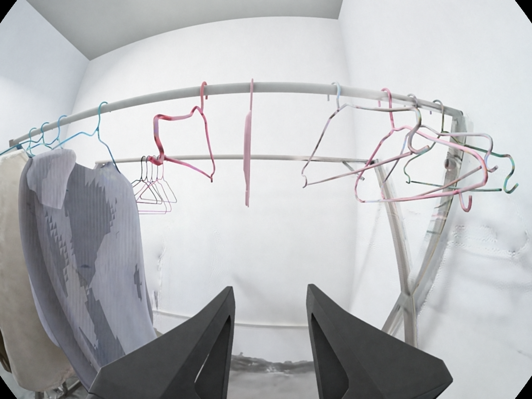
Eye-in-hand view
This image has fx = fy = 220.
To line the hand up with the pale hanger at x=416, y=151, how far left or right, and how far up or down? Right: 150mm, up: 65mm.
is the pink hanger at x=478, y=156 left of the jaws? Nope.
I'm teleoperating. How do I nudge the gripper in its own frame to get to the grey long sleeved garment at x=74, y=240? Left: 345mm, down: 82mm, forward: 162mm.
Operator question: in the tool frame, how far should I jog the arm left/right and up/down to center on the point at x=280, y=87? Right: 23mm, up: 153mm.
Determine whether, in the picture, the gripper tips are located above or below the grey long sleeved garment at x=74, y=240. Below.
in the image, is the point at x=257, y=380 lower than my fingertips Yep.
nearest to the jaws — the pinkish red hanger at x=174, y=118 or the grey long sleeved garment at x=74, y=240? The pinkish red hanger.
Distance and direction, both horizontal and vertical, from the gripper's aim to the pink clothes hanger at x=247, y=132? Left: 15mm, up: 75mm.
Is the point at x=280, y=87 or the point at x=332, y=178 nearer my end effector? The point at x=332, y=178.
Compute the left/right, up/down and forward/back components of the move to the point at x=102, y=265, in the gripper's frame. Left: 326mm, down: 154mm, forward: 193mm.
